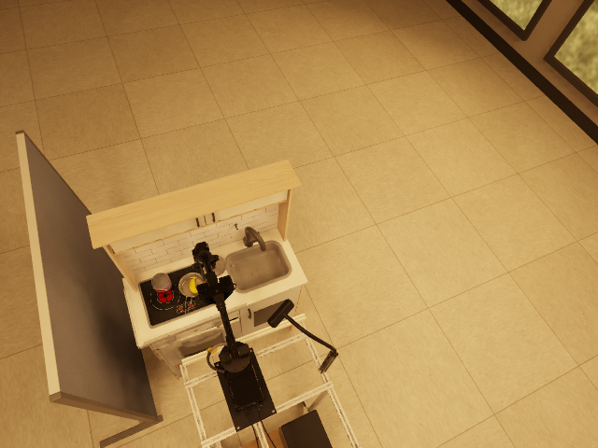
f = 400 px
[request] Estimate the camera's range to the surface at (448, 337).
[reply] 2.21 meters
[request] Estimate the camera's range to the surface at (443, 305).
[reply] 2.31 meters
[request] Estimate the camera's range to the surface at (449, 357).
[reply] 2.16 meters
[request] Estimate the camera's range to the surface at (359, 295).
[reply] 2.30 meters
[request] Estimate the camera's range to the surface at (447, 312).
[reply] 2.29 meters
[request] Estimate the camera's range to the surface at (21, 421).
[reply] 1.82 meters
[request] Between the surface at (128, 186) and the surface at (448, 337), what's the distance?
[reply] 2.15 meters
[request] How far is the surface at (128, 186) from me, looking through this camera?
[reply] 2.55 meters
